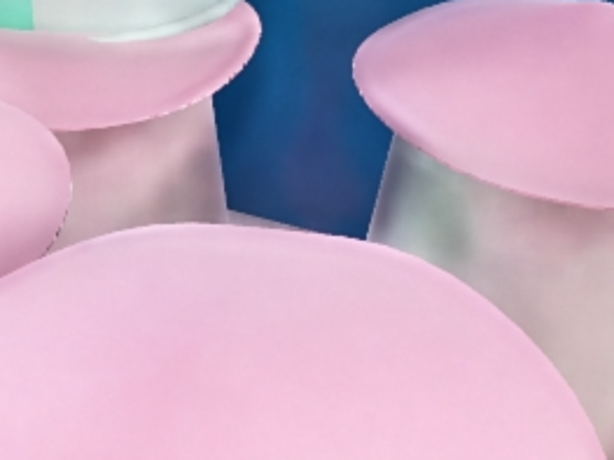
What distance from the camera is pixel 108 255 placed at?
0.108m

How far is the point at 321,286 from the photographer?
0.101 m

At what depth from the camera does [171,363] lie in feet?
0.262

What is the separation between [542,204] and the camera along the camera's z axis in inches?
5.87

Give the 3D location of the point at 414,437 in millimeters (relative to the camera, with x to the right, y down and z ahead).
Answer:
(9, 18, 82)

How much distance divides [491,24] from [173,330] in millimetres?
97

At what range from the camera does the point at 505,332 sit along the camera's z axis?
10.3 cm

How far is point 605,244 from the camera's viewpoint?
0.151m

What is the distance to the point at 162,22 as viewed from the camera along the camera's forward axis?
171 millimetres

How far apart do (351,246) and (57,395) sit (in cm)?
4.5

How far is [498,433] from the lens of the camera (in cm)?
8.7

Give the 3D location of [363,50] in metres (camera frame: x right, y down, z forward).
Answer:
(0.009, -0.030, 0.168)

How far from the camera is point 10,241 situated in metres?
0.117

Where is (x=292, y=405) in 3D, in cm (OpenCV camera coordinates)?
(-0.1, 1.5, 7.9)

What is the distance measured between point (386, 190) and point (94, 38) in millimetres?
57
